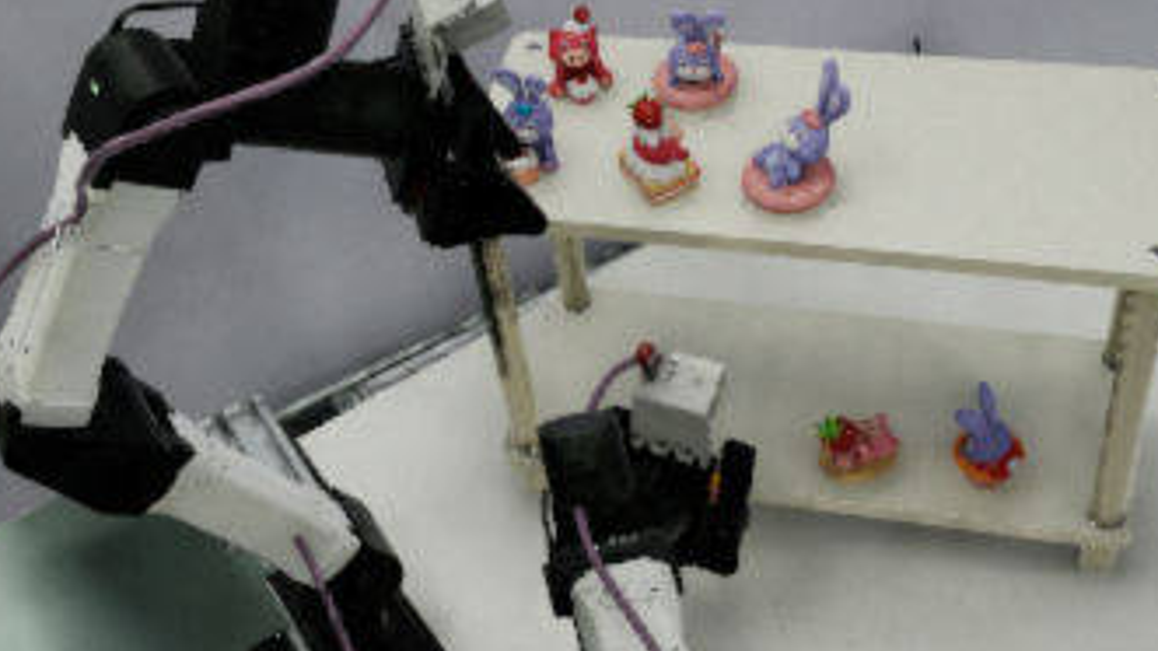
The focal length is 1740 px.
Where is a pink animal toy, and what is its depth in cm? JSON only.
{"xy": [851, 460], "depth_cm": 136.5}
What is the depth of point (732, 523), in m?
1.251
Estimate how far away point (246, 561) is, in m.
1.499
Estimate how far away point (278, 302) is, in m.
1.558
